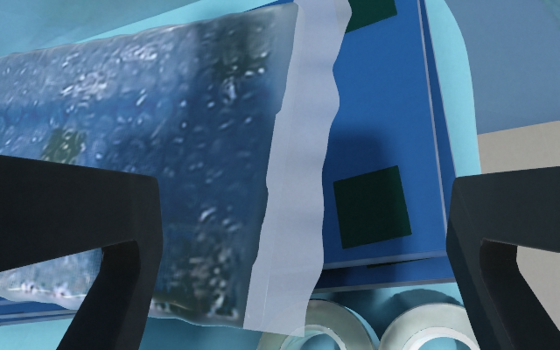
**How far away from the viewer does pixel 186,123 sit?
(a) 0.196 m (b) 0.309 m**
a

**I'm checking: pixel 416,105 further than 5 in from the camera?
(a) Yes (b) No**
a

